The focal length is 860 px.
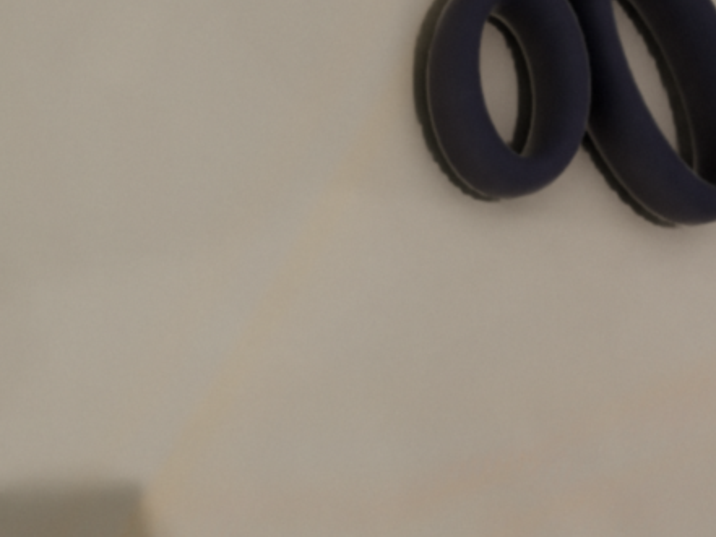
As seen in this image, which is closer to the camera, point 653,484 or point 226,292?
point 226,292

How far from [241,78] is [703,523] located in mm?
151

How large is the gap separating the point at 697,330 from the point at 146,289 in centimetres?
13.5

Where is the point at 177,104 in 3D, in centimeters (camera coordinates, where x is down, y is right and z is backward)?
(-3.5, -3.9, -18.3)

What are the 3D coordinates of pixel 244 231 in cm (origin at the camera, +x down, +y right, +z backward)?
(-0.8, -2.5, -18.5)

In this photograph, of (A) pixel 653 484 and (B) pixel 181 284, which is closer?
(B) pixel 181 284

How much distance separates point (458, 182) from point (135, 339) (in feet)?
0.273

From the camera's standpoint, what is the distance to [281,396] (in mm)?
183

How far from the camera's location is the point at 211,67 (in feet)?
0.614

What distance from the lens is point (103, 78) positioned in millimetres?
178

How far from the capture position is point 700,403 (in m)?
0.222

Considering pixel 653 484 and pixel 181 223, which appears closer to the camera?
pixel 181 223

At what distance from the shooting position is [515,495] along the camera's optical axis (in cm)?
20.0

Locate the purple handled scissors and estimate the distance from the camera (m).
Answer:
(583, 44), 0.204 m

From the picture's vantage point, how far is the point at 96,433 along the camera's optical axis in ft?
0.549

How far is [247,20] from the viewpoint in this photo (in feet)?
0.629

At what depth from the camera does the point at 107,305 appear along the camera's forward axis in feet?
0.563

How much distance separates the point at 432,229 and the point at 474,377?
3.5 centimetres
